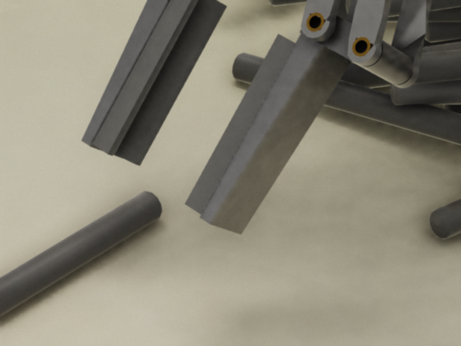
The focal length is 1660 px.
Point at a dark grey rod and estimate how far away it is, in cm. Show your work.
Position in the image: (63, 252)
Endpoints: (66, 237), (83, 264)
Size in the image = √((83 - 66)² + (264 - 237)²) = 32 px
Actual size ≈ 1.1 cm
Depth = focal length × actual size / size in the image = 1660 × 1.1 / 32 = 57.1 cm
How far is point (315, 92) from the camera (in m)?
0.518
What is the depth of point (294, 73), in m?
0.509
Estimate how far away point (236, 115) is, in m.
0.518
